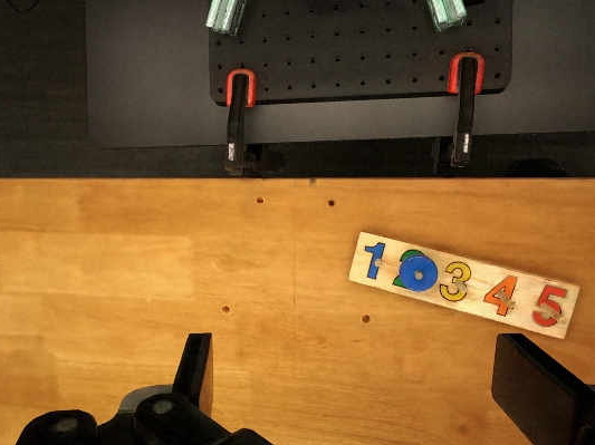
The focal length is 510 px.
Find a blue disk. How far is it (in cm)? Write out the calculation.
Location: (414, 262)
Endpoints: (398, 273), (437, 273)
Span in the image = 437 - 398 = 39 px
True span ≈ 3.8 cm
Distance from the camera = focal length * true span / span in the image = 510 * 3.8 / 39 = 49.7 cm
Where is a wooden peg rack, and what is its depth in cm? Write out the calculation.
Location: (555, 297)
Endpoints: (353, 257), (572, 311)
Span in the image = sqrt((572 - 353)^2 + (311 - 257)^2) = 226 px
True span ≈ 21.6 cm
Distance from the camera = focal length * true span / span in the image = 510 * 21.6 / 226 = 48.7 cm
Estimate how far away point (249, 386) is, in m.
0.595
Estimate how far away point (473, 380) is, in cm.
53.7
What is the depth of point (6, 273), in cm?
65.9
